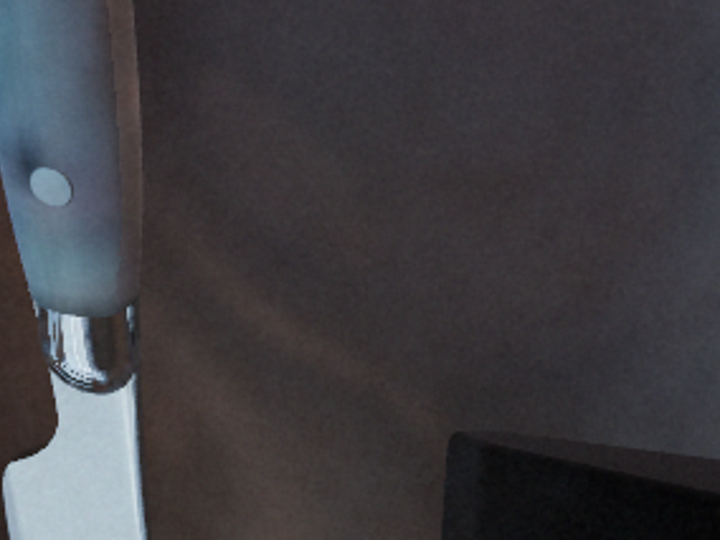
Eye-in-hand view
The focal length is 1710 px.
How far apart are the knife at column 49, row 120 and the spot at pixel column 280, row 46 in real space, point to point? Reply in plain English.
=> The actual distance between the knife at column 49, row 120 and the spot at pixel column 280, row 46 is close to 9.7 cm.
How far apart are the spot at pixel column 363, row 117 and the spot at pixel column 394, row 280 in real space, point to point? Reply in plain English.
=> The actual distance between the spot at pixel column 363, row 117 and the spot at pixel column 394, row 280 is close to 3.0 cm.
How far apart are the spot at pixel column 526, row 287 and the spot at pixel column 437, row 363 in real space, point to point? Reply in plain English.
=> The actual distance between the spot at pixel column 526, row 287 and the spot at pixel column 437, row 363 is close to 2.2 cm.
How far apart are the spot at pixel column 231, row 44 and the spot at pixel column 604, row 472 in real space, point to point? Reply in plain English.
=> The actual distance between the spot at pixel column 231, row 44 and the spot at pixel column 604, row 472 is close to 18.7 cm.
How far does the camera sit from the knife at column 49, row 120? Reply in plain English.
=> The knife at column 49, row 120 sits 17.9 cm from the camera.
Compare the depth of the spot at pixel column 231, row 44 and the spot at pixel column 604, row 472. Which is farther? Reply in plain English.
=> Of the spot at pixel column 231, row 44 and the spot at pixel column 604, row 472, the camera is farther from the spot at pixel column 231, row 44.
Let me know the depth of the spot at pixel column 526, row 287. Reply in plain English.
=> From the viewpoint of this photo, the spot at pixel column 526, row 287 is 28.3 cm away.
